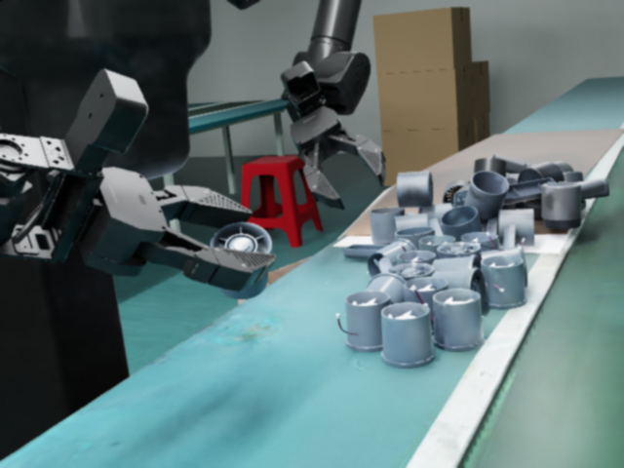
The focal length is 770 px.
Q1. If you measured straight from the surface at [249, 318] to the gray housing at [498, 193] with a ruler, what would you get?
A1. They're about 49.4 cm apart.

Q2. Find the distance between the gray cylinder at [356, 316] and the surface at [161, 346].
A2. About 211.0 cm apart.

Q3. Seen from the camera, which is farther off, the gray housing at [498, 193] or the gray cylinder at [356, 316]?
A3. The farther one is the gray housing.

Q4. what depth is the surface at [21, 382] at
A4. Its depth is about 113.1 cm.

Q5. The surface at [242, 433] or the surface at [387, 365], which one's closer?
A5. That's the surface at [242, 433].

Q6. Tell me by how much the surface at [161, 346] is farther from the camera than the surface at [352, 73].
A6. Around 157.4 cm, I think.

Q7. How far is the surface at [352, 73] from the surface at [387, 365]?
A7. I get 61.6 cm.

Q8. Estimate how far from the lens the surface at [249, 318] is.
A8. Close to 103.1 cm.

